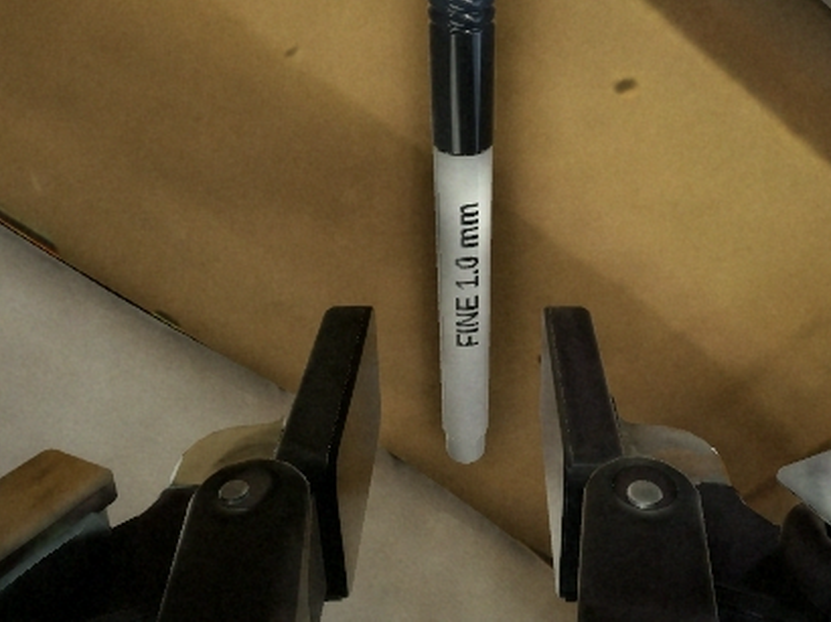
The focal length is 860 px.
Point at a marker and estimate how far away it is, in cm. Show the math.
Pixel: (457, 353)
Opposite edges: (440, 304), (489, 304)
Size in the image = 489 − 440 = 49 px
Real size ≈ 1.1 cm
Distance from the camera = focal length × real size / size in the image = 860 × 1.1 / 49 = 19.3 cm
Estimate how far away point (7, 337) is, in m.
0.176
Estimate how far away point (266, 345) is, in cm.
21.4
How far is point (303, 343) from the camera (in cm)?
21.3
